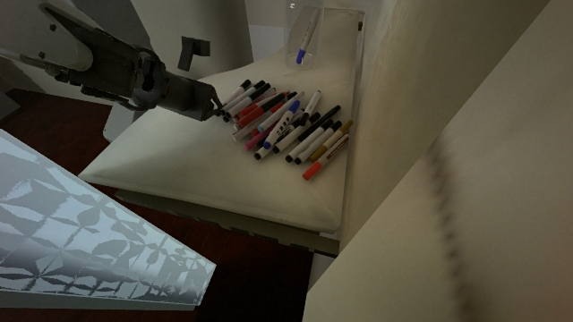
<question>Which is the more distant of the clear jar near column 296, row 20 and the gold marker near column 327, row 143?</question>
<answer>the clear jar</answer>
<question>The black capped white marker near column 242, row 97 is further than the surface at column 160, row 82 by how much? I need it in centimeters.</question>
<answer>16.9 cm</answer>
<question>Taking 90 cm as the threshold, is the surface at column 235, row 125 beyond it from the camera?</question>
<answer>nope</answer>
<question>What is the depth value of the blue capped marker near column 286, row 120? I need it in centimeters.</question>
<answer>41.3 cm</answer>
